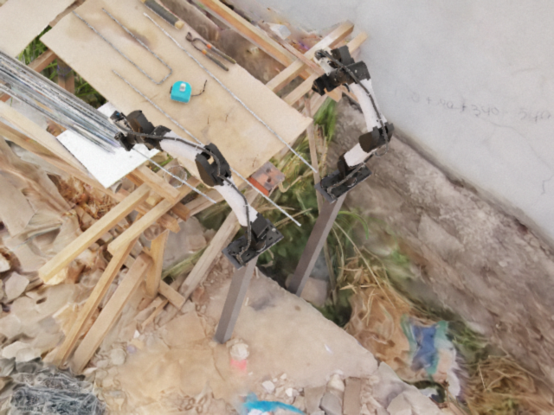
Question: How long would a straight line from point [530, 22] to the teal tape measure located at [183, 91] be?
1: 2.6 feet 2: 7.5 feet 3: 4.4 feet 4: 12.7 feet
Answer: 3

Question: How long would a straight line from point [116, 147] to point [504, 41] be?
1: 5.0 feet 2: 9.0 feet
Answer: 1

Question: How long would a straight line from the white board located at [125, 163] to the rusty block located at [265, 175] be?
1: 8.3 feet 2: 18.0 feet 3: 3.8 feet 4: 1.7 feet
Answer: 4

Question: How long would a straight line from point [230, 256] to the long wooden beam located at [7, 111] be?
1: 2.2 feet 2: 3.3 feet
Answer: 2

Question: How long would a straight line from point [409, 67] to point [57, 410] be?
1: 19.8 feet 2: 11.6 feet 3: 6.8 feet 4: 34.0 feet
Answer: 3

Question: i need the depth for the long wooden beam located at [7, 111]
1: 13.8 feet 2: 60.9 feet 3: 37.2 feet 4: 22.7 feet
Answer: 1

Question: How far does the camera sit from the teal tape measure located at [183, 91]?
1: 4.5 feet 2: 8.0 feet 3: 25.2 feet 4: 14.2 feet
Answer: 4

